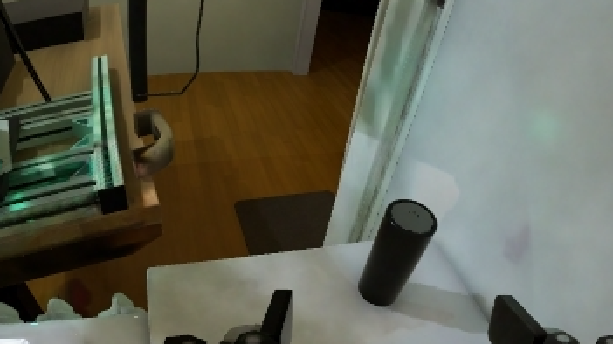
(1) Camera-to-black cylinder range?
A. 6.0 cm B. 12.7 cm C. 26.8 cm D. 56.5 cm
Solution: C. 26.8 cm
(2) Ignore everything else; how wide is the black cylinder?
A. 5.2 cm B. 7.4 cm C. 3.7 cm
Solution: C. 3.7 cm
